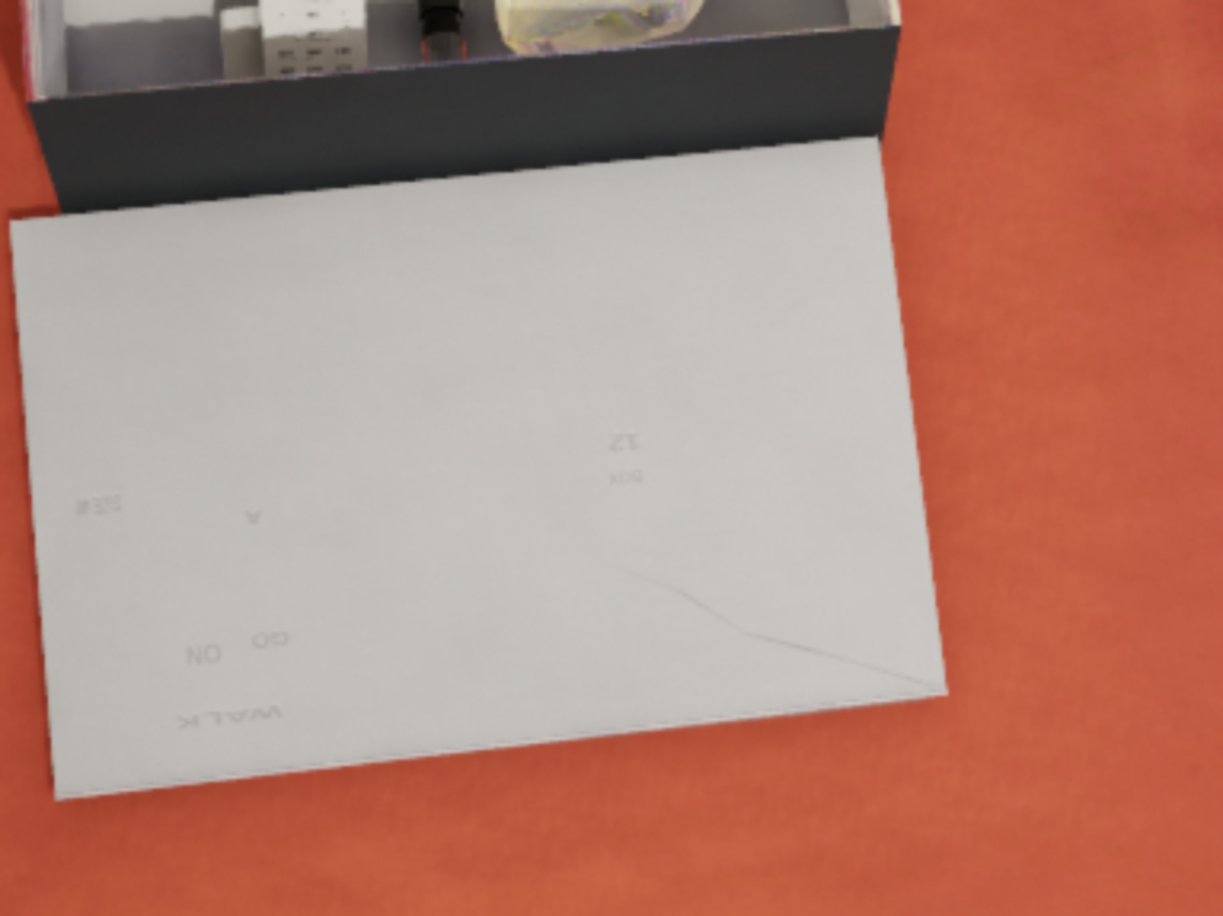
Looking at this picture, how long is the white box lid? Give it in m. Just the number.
0.35
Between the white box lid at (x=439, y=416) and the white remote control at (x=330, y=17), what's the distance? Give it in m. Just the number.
0.18
